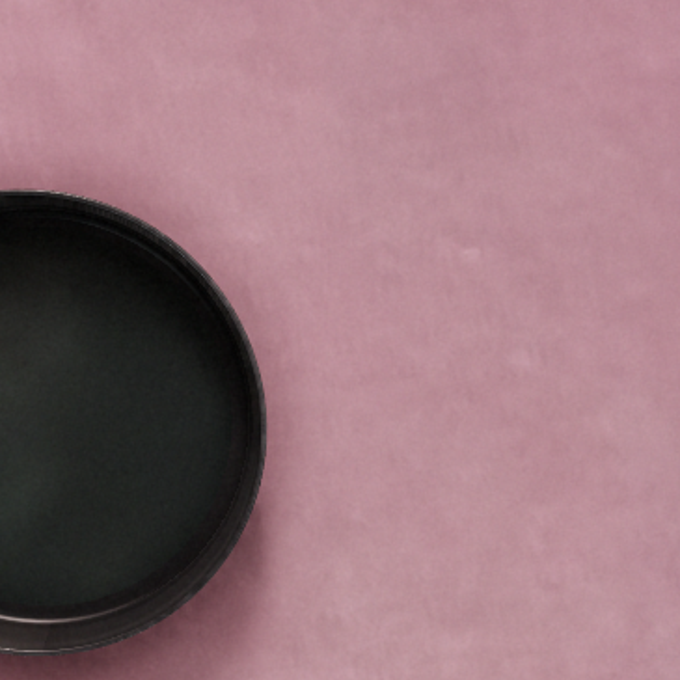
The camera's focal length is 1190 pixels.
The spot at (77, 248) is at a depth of 8 inches.
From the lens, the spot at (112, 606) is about 9 inches away.
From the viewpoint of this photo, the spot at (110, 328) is 8 inches away.
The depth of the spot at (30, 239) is 8 inches.
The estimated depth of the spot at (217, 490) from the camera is 9 inches.
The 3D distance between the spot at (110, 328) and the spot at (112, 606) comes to 2 inches.
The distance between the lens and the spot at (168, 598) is 8 inches.
